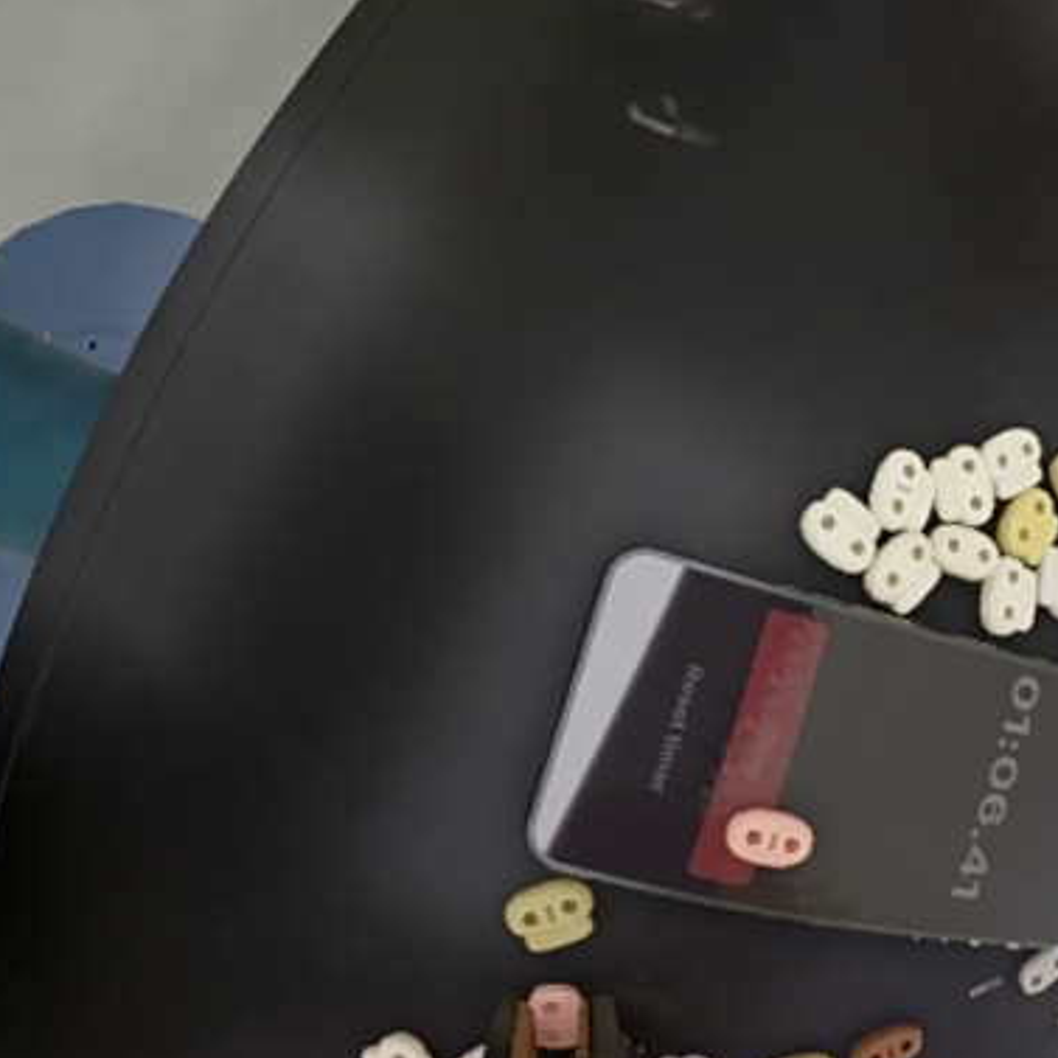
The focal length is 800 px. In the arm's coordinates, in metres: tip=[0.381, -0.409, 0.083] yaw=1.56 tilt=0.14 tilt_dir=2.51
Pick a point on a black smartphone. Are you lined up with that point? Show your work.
Black smartphone: at (815, 702)
Going straight down, the gripper lands at: (553, 976)
Error right in the image ~ 0.059 m
Error up in the image ~ 0.068 m
Image right, in the arm's axes = (cos(yaw), sin(yaw)) = (cos(1.56), sin(1.56)) = (0.011, 1.000)
Image up, in the arm's axes = (-sin(yaw), cos(yaw)) = (-1.000, 0.011)
Move = error right * image right + error up * image up = 0.059 * (0.011, 1.000) + 0.068 * (-1.000, 0.011) = (-0.067, 0.060) m
New position = tip + move = (0.381, -0.409) + (-0.067, 0.060) = (0.314, -0.349) m
Length of the move = sqrt((-0.067)**2 + 0.060**2) = 0.090 m
Lined up (within 0.02 m)? 0.090 >= 0.02, so no
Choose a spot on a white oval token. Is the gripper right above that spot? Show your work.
White oval token: at (910, 557)
Going straight down, the gripper lands at: (553, 976)
Error right in the image ~ 0.085 m
Error up in the image ~ 0.100 m
Image right, in the arm's axes = (cos(yaw), sin(yaw)) = (cos(1.56), sin(1.56)) = (0.011, 1.000)
Image up, in the arm's axes = (-sin(yaw), cos(yaw)) = (-1.000, 0.011)
Move = error right * image right + error up * image up = 0.085 * (0.011, 1.000) + 0.100 * (-1.000, 0.011) = (-0.099, 0.086) m
New position = tip + move = (0.381, -0.409) + (-0.099, 0.086) = (0.282, -0.323) m
Length of the move = sqrt((-0.099)**2 + 0.086**2) = 0.131 m
Lined up (within 0.02 m)? 0.131 >= 0.02, so no
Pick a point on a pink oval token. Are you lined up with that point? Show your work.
Pink oval token: at (761, 820)
Going straight down, the gripper lands at: (553, 976)
Error right in the image ~ 0.046 m
Error up in the image ~ 0.042 m
Image right, in the arm's axes = (cos(yaw), sin(yaw)) = (cos(1.56), sin(1.56)) = (0.011, 1.000)
Image up, in the arm's axes = (-sin(yaw), cos(yaw)) = (-1.000, 0.011)
Move = error right * image right + error up * image up = 0.046 * (0.011, 1.000) + 0.042 * (-1.000, 0.011) = (-0.041, 0.046) m
New position = tip + move = (0.381, -0.409) + (-0.041, 0.046) = (0.340, -0.363) m
Length of the move = sqrt((-0.041)**2 + 0.046**2) = 0.062 m
Lined up (within 0.02 m)? 0.062 >= 0.02, so no
